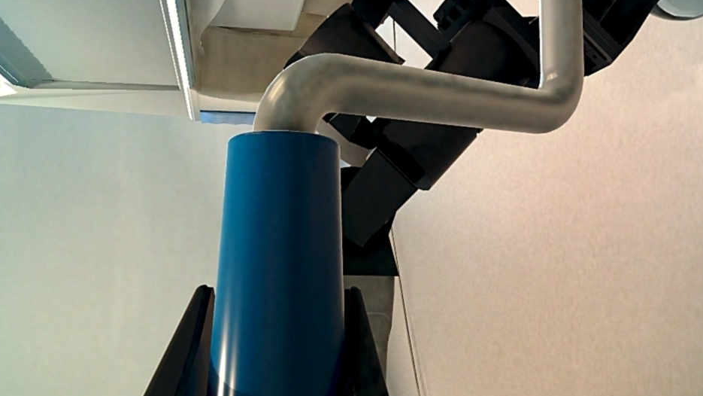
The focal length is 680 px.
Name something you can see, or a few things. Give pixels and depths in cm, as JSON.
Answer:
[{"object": "bed crank", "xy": [282, 174], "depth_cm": 11.1}]

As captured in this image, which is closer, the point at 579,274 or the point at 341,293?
the point at 341,293

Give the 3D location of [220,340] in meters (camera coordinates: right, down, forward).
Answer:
(-0.021, 0.023, 0.110)

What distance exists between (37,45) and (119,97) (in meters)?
0.121

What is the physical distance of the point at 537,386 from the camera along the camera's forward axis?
1.099m

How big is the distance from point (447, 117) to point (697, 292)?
698 mm

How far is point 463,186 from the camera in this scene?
56.95 inches

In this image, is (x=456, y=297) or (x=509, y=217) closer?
(x=509, y=217)

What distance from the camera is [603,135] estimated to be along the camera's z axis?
3.024 feet

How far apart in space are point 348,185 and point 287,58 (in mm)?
191

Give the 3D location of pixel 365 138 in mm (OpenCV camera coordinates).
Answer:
(9, -38, 434)

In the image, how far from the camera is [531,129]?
0.169m

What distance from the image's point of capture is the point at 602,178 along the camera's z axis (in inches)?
36.30

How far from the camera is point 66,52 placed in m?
0.433

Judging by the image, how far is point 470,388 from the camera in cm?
139.2

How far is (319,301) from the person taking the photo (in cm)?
11.0

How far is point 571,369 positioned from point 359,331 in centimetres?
96.0

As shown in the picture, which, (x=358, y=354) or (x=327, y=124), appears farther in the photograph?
(x=327, y=124)
